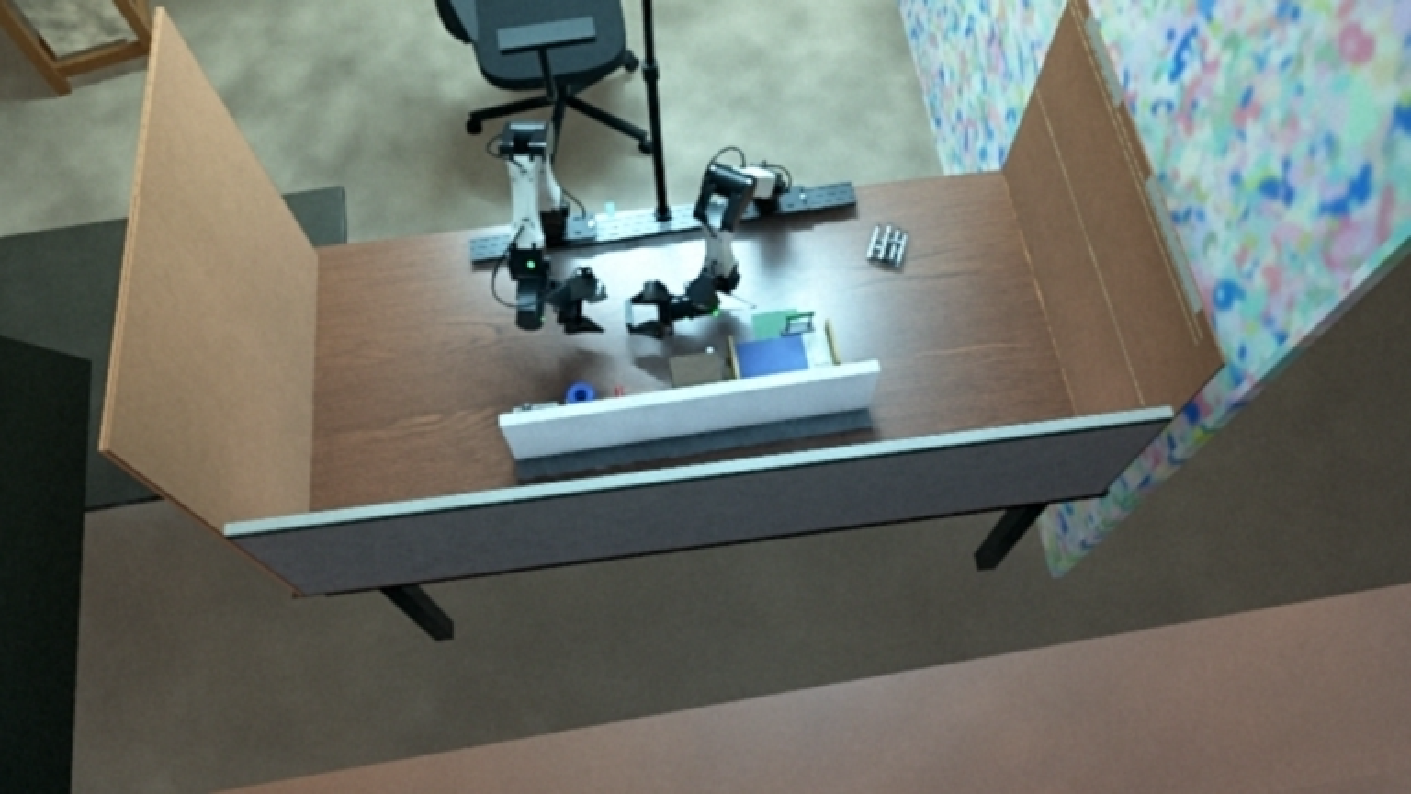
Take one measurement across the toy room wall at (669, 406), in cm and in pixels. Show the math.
True span ≈ 76.8 cm
Endpoints: (503, 431), (878, 375)
Span in the image = √((878 − 503)² + (431 − 375)²) = 379 px
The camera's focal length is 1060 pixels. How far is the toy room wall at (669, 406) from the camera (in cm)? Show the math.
Distance = focal length × true span / span in the image = 1060 × 76.8 / 379 = 214.8 cm
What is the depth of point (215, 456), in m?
1.80
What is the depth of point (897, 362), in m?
2.37
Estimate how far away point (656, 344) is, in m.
2.39
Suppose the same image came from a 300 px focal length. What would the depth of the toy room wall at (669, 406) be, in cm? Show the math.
Distance = focal length × true span / span in the image = 300 × 76.8 / 379 = 60.8 cm
